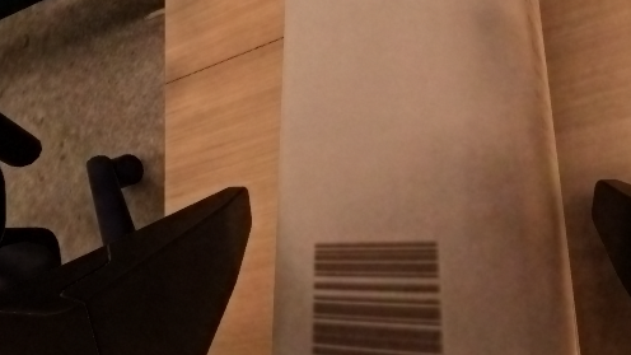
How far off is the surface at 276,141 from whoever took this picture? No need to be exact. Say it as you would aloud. seven inches
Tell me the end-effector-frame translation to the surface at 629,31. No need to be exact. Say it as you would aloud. right two inches, up one inch and forward one inch
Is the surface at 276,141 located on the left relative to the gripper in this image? yes
